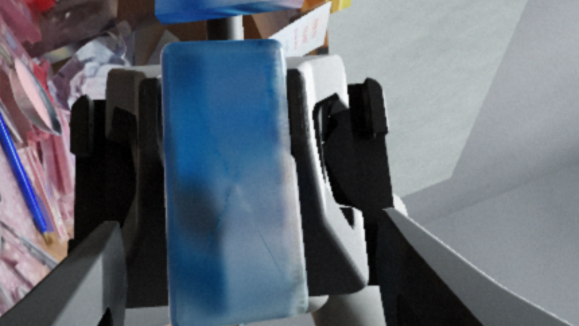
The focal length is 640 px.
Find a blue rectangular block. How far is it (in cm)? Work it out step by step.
Location: (245, 240)
Opposite edges: (228, 40), (239, 324)
Span in the image = √((239 - 228)² + (324 - 40)²) = 284 px
Physical span ≈ 5.0 cm
Distance = focal length · physical span / span in the image = 640 · 5.0 / 284 = 11.3 cm
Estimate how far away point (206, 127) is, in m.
0.113
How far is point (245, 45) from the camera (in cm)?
11.6
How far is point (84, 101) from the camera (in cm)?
20.7
